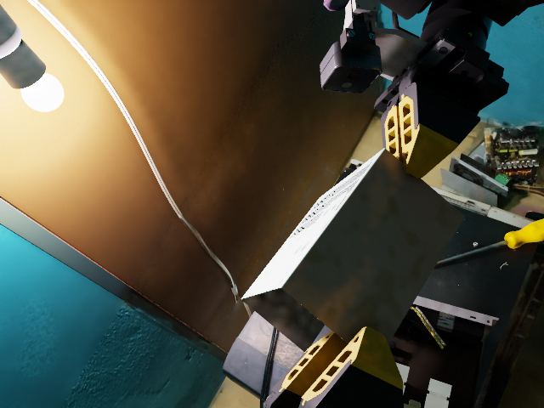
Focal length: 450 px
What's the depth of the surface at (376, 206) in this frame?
around 13.3 inches
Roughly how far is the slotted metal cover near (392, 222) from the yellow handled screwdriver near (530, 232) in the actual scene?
around 12.8 inches
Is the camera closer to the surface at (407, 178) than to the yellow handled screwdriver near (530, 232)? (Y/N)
Y
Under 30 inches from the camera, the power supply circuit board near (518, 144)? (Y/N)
N
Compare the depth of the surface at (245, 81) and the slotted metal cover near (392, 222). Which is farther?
the surface at (245, 81)
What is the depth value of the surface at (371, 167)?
around 13.6 inches
